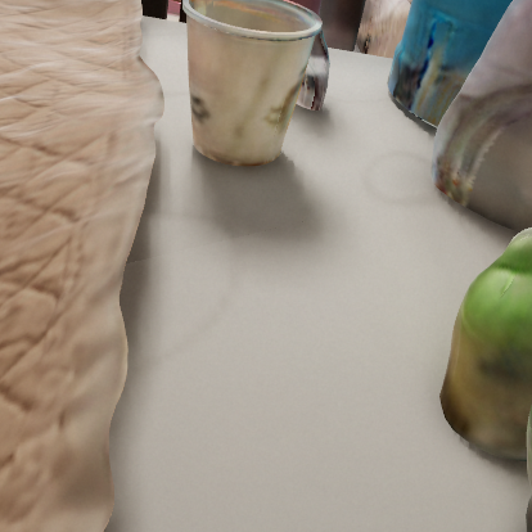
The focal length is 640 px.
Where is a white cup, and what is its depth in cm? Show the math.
Location: (237, 43)
Endpoints: (189, 77), (302, 77)
Apparent size = 302 - 189 = 113 px
Physical size ~ 6.1 cm
Distance from the camera = focal length * physical size / apparent size = 640 * 6.1 / 113 = 34.5 cm
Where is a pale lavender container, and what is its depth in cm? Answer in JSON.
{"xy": [497, 153], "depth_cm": 34.8}
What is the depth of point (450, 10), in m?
0.423
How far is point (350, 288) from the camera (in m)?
0.288
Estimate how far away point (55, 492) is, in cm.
15.6
